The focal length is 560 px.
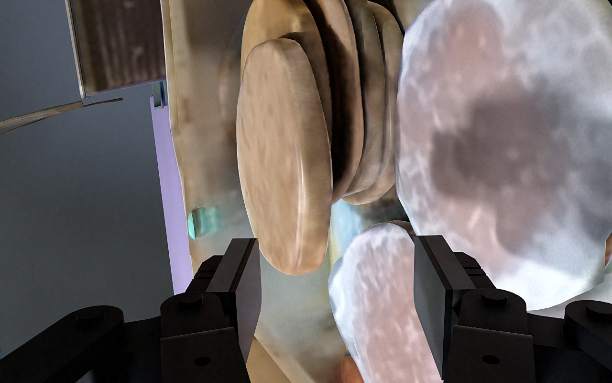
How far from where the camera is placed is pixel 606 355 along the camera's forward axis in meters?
0.10

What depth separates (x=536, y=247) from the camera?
164 mm

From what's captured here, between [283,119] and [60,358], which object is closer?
[60,358]

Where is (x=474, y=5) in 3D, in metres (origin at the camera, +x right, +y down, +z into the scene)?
(0.053, -0.059, 0.175)

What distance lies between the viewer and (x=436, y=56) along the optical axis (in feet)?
0.65

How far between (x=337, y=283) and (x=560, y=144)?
0.17 metres

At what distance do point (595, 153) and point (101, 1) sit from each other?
0.35 metres

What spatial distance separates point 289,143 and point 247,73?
5.9 cm

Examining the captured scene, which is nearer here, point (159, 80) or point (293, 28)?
point (293, 28)

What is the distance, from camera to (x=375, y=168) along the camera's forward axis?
0.792 ft

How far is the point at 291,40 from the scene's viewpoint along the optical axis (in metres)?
0.22

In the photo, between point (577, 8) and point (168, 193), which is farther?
point (168, 193)

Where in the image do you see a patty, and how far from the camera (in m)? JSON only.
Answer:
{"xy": [287, 193], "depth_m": 0.216}

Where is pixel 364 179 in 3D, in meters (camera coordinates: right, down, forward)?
(0.025, -0.005, 0.244)

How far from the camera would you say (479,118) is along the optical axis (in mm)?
180

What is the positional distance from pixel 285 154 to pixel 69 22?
244 millimetres

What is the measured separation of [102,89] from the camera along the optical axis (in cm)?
39.6

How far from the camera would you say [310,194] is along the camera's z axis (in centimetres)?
20.3
